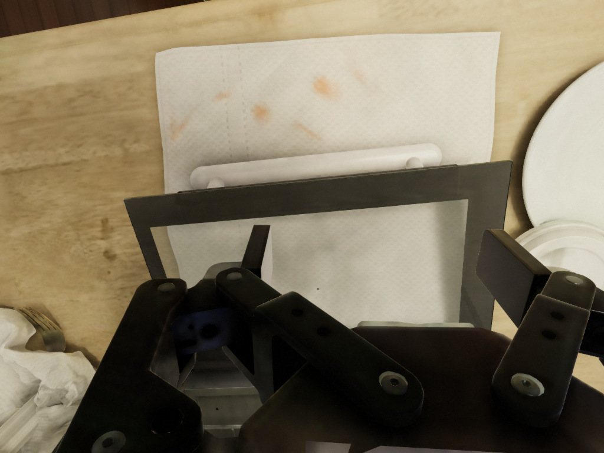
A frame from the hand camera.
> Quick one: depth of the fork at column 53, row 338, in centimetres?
39.2 cm.
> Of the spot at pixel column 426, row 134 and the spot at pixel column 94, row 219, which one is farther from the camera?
The spot at pixel column 94, row 219.
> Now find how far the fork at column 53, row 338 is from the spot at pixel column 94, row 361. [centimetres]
4.8 cm.
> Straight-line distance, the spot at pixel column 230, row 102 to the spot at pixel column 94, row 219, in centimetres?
17.2 cm.
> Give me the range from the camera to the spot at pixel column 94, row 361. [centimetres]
39.8 cm.
